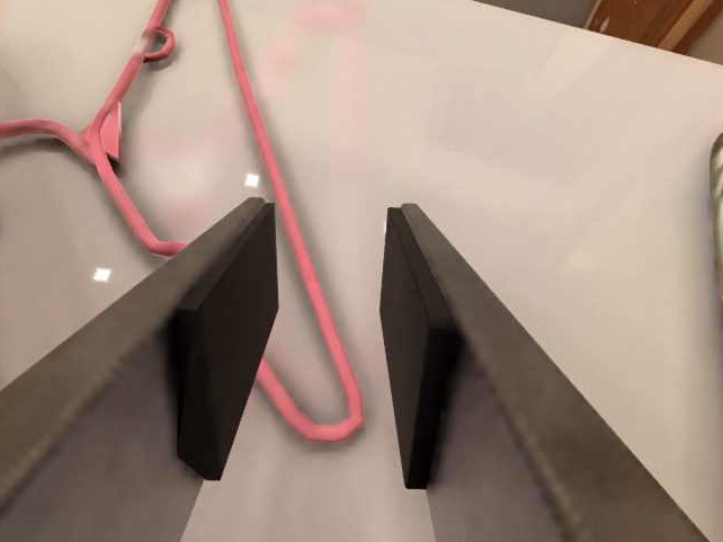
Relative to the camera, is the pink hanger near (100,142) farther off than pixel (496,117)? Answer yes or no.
No
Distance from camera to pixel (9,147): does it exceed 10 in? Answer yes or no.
No
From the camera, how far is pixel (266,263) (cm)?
8.1 cm
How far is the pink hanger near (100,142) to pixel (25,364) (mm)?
89 mm
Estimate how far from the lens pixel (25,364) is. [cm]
12.1 cm
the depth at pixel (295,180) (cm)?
16.1 cm
